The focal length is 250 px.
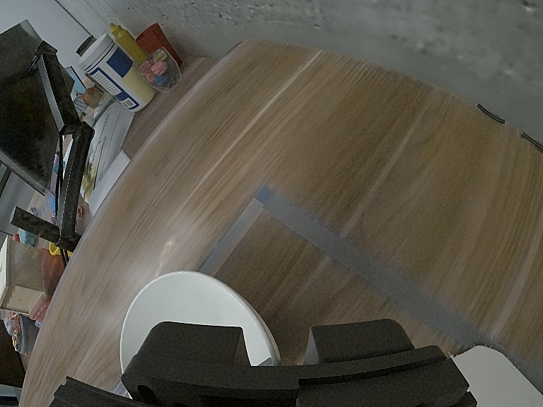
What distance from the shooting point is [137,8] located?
530 millimetres

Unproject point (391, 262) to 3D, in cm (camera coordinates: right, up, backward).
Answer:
(10.2, -5.0, -19.6)

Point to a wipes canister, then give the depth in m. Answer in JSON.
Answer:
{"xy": [129, 83], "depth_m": 0.525}

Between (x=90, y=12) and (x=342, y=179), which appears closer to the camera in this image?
(x=342, y=179)

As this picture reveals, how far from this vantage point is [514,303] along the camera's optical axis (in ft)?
0.450

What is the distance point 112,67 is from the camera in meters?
0.467

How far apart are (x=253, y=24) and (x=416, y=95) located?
30.1 centimetres

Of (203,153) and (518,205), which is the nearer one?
(518,205)

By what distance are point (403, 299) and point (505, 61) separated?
0.248 metres

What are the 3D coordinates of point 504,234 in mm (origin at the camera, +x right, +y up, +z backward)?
(212, -29, -162)

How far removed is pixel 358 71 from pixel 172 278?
31.2cm

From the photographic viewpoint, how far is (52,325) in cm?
32.7

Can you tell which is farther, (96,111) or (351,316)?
(96,111)

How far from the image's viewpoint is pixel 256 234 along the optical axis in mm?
250

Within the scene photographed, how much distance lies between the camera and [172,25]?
53.6cm

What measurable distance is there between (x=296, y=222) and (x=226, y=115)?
18.7 cm

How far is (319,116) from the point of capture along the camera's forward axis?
10.90 inches

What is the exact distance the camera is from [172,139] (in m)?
0.356
